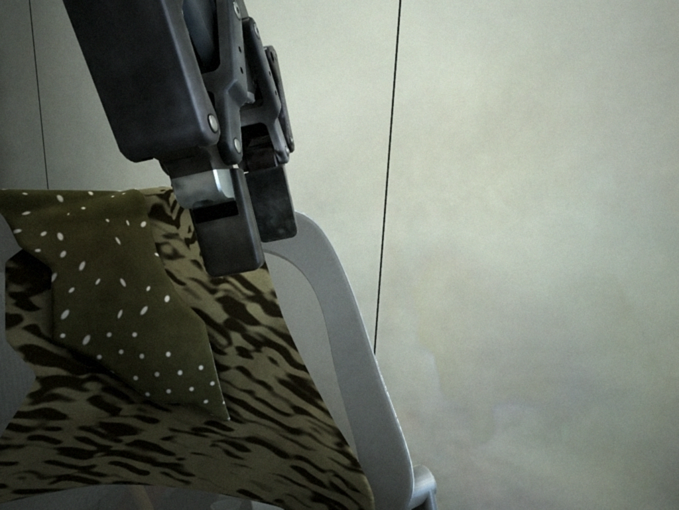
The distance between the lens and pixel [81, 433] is 10 inches.
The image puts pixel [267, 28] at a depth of 54 inches.
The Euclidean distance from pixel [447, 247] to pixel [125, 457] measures 41 inches.
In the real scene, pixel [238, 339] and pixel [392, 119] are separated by 42 inches, point to point.
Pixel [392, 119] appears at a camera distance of 47 inches.
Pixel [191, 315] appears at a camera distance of 10 inches.
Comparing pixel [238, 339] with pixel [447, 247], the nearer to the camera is pixel [238, 339].
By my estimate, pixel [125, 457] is 11 inches from the camera.
